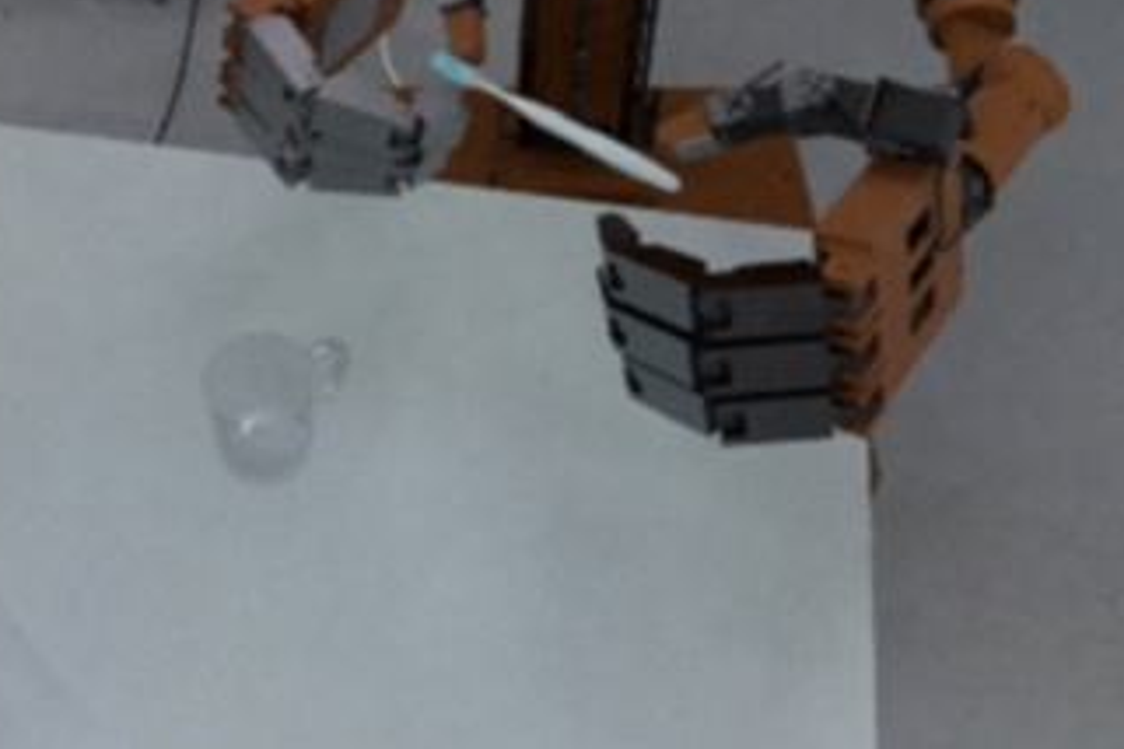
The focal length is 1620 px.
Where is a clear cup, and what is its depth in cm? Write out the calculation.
Pixel: (246, 411)
Endpoints: (274, 333), (274, 486)
Span in pixels = 486 − 333 = 153 px
Real span ≈ 10.3 cm
Depth = focal length × real span ÷ span in pixels = 1620 × 10.3 ÷ 153 = 109.1 cm
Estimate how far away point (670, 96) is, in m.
2.095
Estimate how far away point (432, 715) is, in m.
0.996
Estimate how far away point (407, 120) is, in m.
0.989
